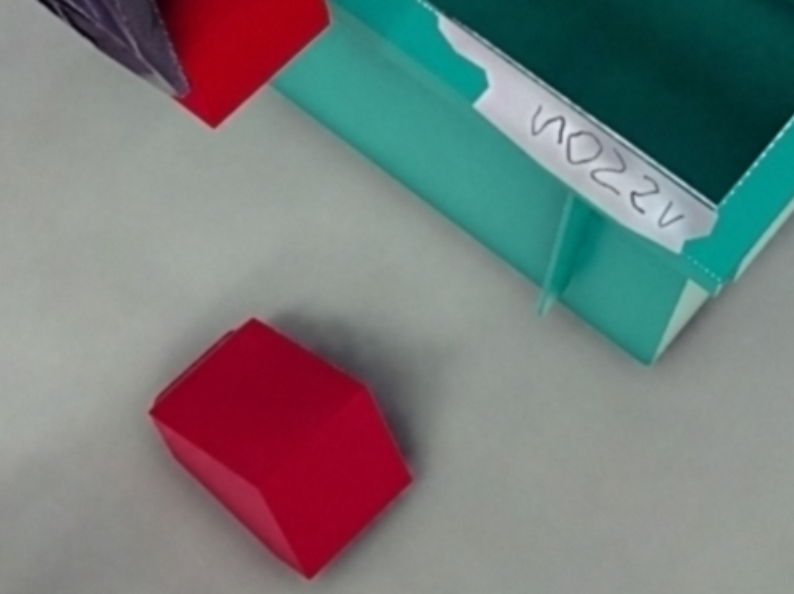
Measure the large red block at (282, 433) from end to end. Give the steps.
Actual size ~ 5.1 cm
Edges: (202, 354), (370, 521)
Size in the image = sqrt((370 - 202)**2 + (521 - 354)**2) = 237 px
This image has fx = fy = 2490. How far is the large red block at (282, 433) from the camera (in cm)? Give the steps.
Distance = focal length * actual size / size in the image = 2490 * 5.1 / 237 = 53.6 cm
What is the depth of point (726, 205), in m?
0.481
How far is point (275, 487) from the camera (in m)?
0.504
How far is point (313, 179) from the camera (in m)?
0.569
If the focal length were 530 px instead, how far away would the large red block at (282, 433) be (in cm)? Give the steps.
Distance = focal length * actual size / size in the image = 530 * 5.1 / 237 = 11.4 cm
